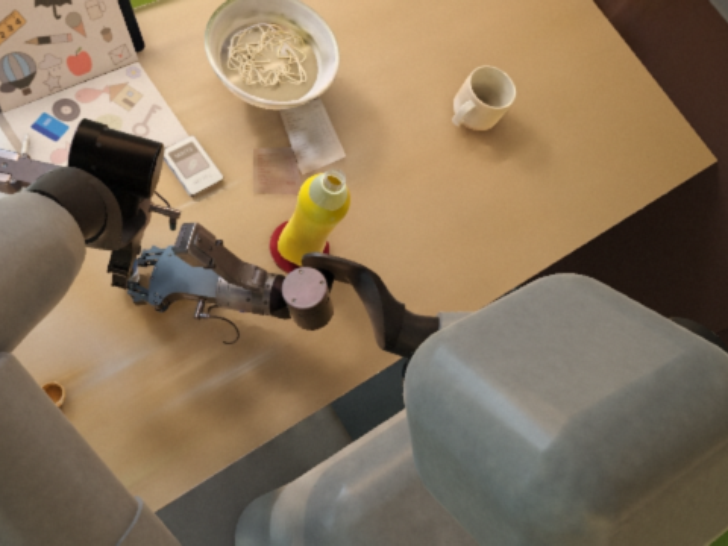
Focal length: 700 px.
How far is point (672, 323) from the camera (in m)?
0.36
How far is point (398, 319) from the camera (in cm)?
88.8
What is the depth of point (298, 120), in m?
1.14
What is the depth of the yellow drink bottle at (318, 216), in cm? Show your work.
True size ~ 5.7 cm
Edges: (295, 207), (336, 224)
Size in pixels = sqrt((336 - 295)**2 + (224 - 207)**2) = 44 px
Distance from the camera = focal length * true size / size in pixels = 700 * 5.7 / 44 = 90.7 cm
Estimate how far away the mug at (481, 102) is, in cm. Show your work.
True size ~ 10.9 cm
Edges: (465, 126), (502, 71)
Size in pixels = sqrt((502 - 465)**2 + (126 - 71)**2) = 66 px
Distance from the camera = focal length * true size / size in pixels = 700 * 10.9 / 66 = 115.6 cm
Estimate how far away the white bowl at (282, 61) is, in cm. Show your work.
True size ~ 20.4 cm
Edges: (206, 54), (339, 54)
Size in pixels = 339 - 206 = 133 px
Distance from the camera = focal length * true size / size in pixels = 700 * 20.4 / 133 = 107.4 cm
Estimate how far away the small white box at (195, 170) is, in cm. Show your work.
True size ~ 8.9 cm
Edges: (176, 143), (208, 189)
Size in pixels = sqrt((208 - 176)**2 + (189 - 143)**2) = 56 px
Distance from the camera = focal length * true size / size in pixels = 700 * 8.9 / 56 = 111.2 cm
